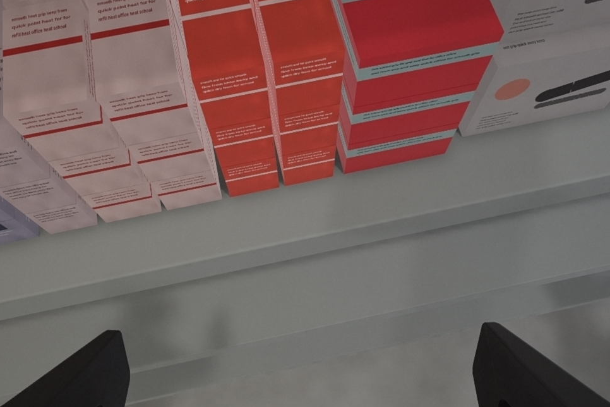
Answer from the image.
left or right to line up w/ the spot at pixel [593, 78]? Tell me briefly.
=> Right, I think.
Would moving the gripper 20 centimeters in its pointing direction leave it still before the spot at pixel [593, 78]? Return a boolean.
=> true
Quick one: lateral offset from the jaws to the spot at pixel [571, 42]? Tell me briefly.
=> About 15.5 centimeters to the right.
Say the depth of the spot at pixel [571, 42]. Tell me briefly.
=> Roughly 31.5 centimeters from the viewpoint.
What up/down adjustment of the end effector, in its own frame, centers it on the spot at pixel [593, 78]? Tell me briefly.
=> Go 2.1 centimeters down.
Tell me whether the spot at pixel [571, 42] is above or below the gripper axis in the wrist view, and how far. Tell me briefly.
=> You need 0.6 centimeters up.
